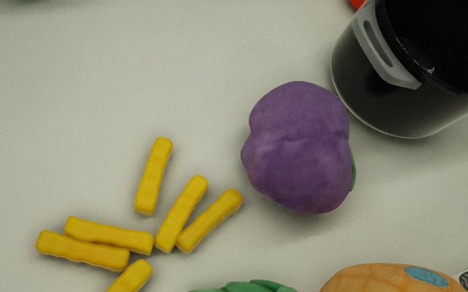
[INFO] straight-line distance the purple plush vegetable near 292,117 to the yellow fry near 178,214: 9.1cm
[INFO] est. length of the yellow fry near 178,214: 5.3cm
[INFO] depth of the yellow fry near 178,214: 31.0cm
